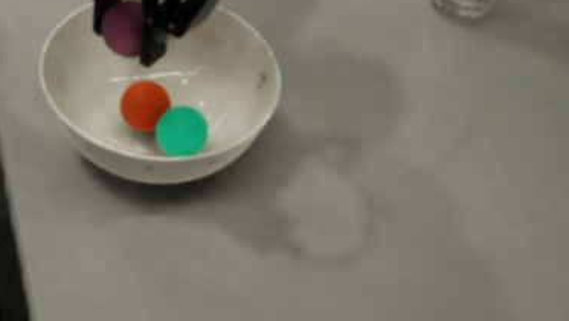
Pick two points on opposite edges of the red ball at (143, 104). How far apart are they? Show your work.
Actual size ≈ 3.9 cm
Edges: (129, 125), (158, 84)
Apparent size = √((158 - 129)² + (125 - 84)²) = 50 px
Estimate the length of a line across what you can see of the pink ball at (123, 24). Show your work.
Actual size ≈ 3.8 cm
Edges: (123, 0), (123, 56)
Apparent size = 56 - 0 = 56 px
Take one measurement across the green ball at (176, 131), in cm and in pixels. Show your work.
Actual size ≈ 3.9 cm
Edges: (155, 131), (208, 131)
Apparent size = 208 - 155 = 53 px
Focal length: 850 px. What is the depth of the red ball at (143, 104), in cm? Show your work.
Depth = focal length × actual size / apparent size = 850 × 3.9 / 50 = 66.3 cm
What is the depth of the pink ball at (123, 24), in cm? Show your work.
Depth = focal length × actual size / apparent size = 850 × 3.8 / 56 = 57.7 cm
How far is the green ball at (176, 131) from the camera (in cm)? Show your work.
Depth = focal length × actual size / apparent size = 850 × 3.9 / 53 = 62.5 cm
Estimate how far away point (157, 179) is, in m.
0.595
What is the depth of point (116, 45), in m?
0.570
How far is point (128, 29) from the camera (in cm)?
56.4
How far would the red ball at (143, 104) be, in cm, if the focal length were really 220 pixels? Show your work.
Depth = focal length × actual size / apparent size = 220 × 3.9 / 50 = 17.2 cm
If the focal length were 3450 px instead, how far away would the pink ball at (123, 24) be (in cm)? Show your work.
Depth = focal length × actual size / apparent size = 3450 × 3.8 / 56 = 234.1 cm
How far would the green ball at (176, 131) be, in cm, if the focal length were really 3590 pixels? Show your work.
Depth = focal length × actual size / apparent size = 3590 × 3.9 / 53 = 264.2 cm
